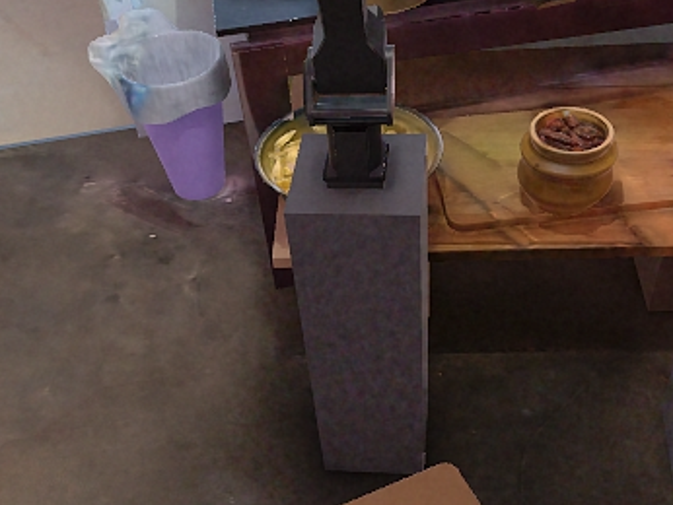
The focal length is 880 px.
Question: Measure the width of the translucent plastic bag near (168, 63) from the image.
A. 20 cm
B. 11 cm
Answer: A.

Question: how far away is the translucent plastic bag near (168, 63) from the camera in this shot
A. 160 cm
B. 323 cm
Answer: A.

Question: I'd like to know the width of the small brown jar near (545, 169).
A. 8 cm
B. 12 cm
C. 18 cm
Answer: B.

